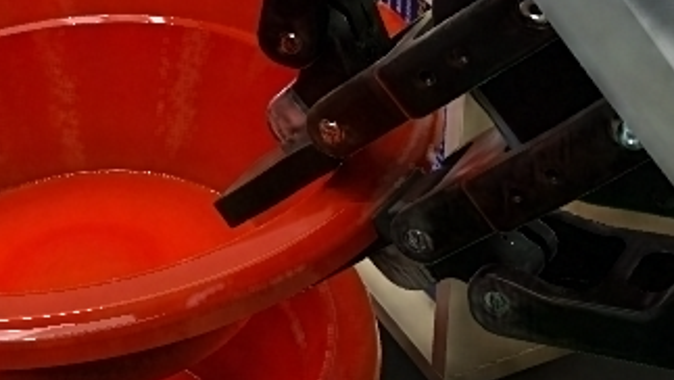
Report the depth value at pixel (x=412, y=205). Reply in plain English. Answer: The depth is 30.4 cm.
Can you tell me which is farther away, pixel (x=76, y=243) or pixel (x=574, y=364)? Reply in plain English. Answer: The farther one is pixel (x=574, y=364).
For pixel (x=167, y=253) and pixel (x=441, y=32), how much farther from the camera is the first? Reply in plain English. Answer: My estimate is 11.6 cm.
